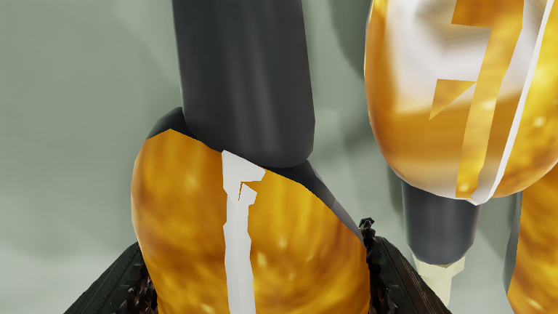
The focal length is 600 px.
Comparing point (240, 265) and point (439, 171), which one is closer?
point (240, 265)

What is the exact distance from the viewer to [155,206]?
0.085 metres

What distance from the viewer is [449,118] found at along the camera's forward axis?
3.96 inches

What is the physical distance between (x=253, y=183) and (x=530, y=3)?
47 mm

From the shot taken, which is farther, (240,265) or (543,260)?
(543,260)

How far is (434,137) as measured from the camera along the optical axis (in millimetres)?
104

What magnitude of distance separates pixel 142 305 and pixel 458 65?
2.51 inches

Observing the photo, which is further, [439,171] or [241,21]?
[439,171]

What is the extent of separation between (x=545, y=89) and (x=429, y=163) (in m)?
0.023

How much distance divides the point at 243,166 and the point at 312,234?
0.047 feet

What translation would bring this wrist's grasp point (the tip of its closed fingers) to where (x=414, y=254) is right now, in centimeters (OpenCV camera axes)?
(3.6, 0.5, 2.9)

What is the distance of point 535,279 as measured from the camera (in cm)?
13.0

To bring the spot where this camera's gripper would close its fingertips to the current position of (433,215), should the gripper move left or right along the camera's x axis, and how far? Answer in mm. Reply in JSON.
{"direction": "right", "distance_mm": 38}

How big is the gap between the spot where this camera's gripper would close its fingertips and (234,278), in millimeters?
35

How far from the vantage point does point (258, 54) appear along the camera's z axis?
8.0 centimetres

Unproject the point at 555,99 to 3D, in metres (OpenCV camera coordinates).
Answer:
(0.045, -0.009, 0.098)

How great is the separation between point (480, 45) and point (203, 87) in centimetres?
4.2

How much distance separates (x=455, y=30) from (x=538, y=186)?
0.159ft

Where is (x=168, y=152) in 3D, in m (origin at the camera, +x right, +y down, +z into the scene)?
(-0.016, -0.001, 0.086)

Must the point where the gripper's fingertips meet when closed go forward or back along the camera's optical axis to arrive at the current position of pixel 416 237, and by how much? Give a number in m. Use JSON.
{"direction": "forward", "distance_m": 0.024}

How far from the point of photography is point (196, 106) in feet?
0.286

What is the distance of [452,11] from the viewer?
88 mm

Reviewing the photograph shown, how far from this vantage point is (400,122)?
105 mm

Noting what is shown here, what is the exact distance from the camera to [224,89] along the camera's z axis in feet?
0.273

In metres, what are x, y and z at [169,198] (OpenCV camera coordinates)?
(-0.015, 0.006, 0.084)
